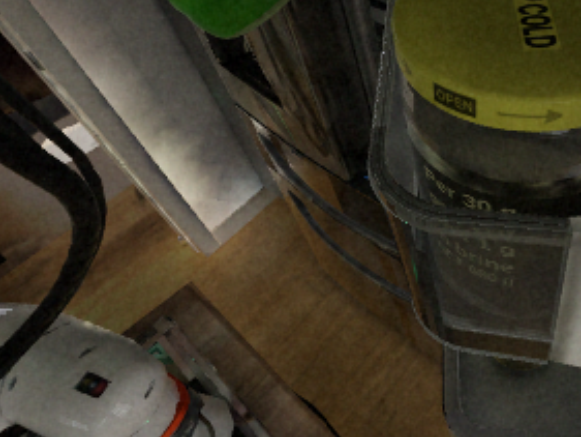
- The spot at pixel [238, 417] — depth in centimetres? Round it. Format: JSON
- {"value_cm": 102}
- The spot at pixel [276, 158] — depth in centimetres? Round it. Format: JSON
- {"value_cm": 129}
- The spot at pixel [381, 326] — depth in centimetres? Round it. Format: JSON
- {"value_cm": 181}
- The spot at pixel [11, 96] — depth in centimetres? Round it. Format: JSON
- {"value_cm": 17}
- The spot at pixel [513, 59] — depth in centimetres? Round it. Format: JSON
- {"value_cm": 11}
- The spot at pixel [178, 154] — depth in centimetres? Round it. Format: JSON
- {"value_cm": 191}
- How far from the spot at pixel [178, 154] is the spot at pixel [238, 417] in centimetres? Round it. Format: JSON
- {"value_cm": 108}
